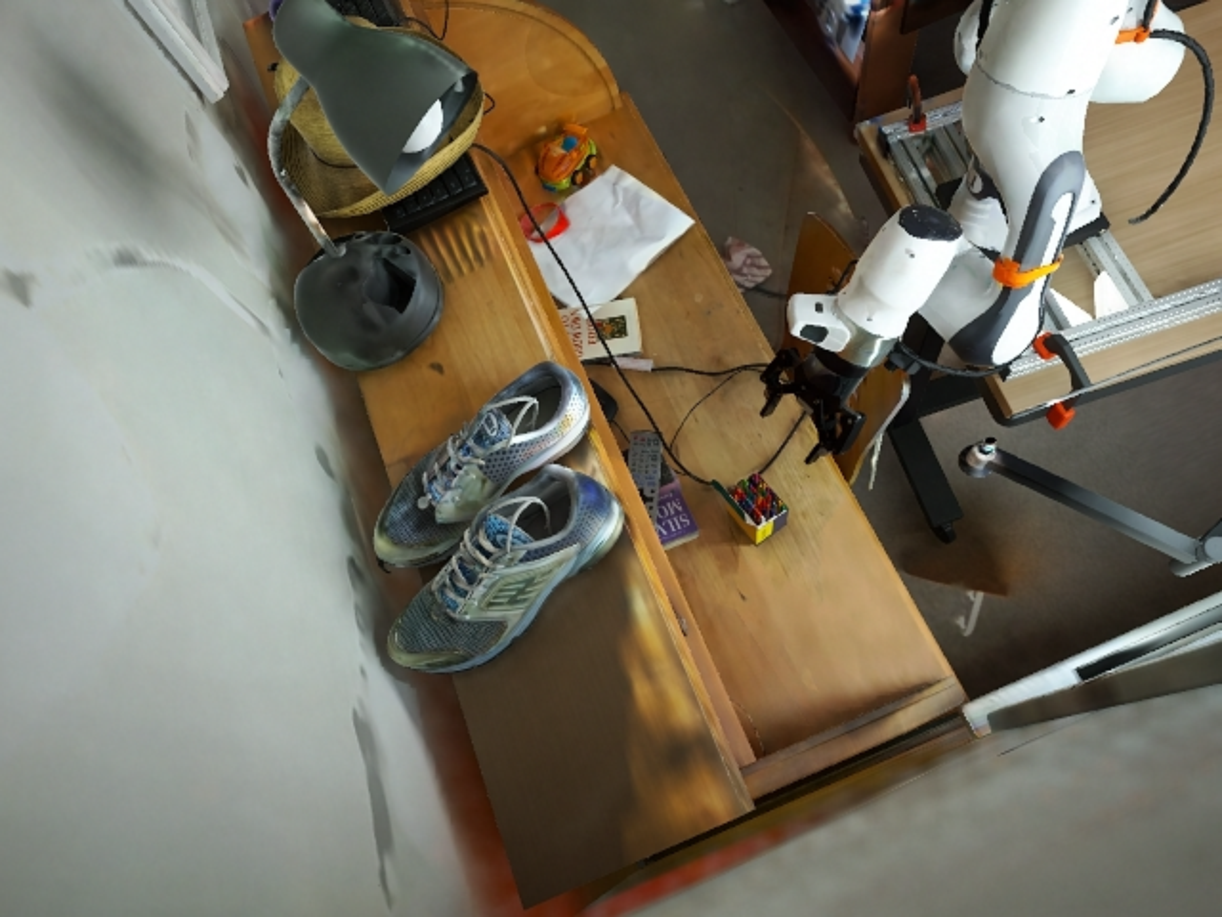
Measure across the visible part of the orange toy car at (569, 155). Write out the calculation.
Actual span ≈ 11.8 cm
Endpoints: (542, 183), (587, 137)
Span in pixels = √((587 − 542)² + (183 − 137)²) = 64 px
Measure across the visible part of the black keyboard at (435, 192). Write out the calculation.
Actual span ≈ 13.3 cm
Endpoints: (383, 218), (478, 171)
Span in pixels = √((478 − 383)² + (218 − 171)²) = 106 px
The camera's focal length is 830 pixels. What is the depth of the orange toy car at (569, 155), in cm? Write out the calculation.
Distance = focal length × actual span ÷ span in pixels = 830 × 11.8 ÷ 64 = 153.0 cm
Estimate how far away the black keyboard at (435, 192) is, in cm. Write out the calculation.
Distance = focal length × actual span ÷ span in pixels = 830 × 13.3 ÷ 106 = 104.1 cm
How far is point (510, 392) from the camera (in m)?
0.84
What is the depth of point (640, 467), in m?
1.24
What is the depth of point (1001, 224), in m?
1.25
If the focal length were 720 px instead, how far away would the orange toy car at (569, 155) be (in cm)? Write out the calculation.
Distance = focal length × actual span ÷ span in pixels = 720 × 11.8 ÷ 64 = 132.8 cm
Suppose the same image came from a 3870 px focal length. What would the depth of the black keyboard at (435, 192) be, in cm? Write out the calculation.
Distance = focal length × actual span ÷ span in pixels = 3870 × 13.3 ÷ 106 = 485.6 cm
